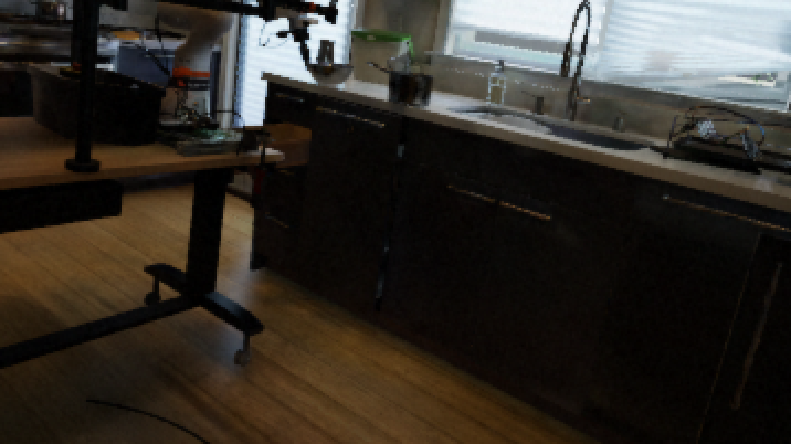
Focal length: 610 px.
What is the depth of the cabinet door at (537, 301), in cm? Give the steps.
Actual size: about 39.9 cm
Edges: (481, 288), (604, 318)
Size in the image = sqrt((604 - 481)^2 + (318 - 288)^2) = 127 px
Depth = focal length * actual size / size in the image = 610 * 39.9 / 127 = 191.6 cm
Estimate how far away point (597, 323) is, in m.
1.80
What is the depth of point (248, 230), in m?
3.27
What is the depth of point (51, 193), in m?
1.46
